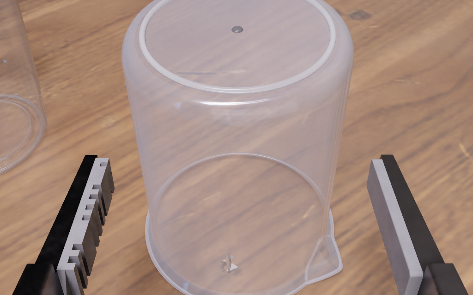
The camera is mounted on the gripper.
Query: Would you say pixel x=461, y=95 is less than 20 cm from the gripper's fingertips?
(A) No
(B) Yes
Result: (B)
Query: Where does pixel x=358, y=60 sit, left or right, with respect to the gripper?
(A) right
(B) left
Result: (A)
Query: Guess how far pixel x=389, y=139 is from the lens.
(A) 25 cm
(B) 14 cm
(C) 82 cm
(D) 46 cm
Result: (A)
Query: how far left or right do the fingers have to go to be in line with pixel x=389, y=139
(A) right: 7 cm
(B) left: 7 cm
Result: (A)
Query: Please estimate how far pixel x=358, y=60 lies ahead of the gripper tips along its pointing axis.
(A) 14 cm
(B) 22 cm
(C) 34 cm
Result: (A)
